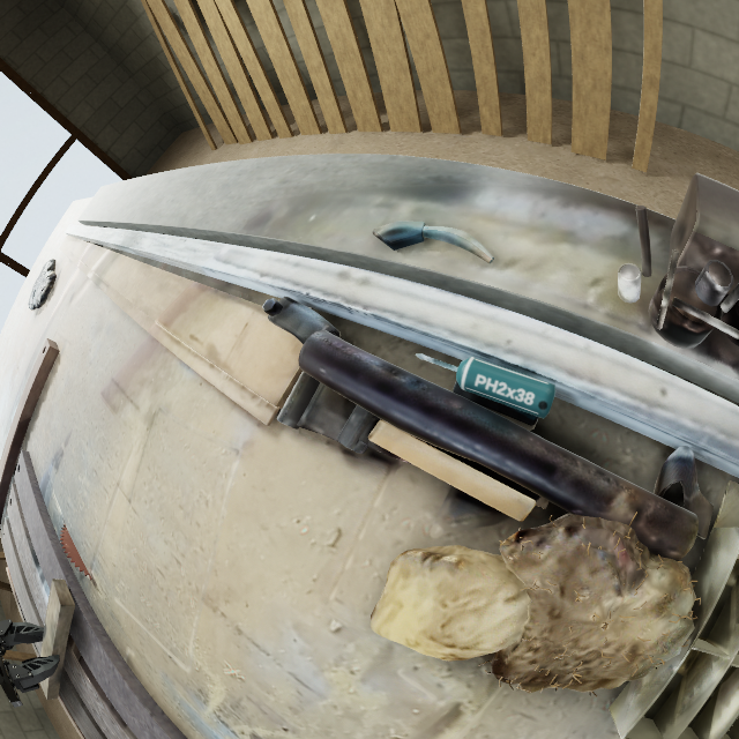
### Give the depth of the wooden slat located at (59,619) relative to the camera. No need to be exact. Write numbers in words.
Twenty-five centimetres

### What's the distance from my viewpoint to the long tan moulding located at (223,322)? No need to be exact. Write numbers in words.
Thirty-four centimetres

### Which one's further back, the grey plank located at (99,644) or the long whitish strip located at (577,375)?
The grey plank

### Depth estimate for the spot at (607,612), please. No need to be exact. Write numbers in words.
Twelve centimetres

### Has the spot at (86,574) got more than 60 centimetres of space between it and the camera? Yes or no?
No

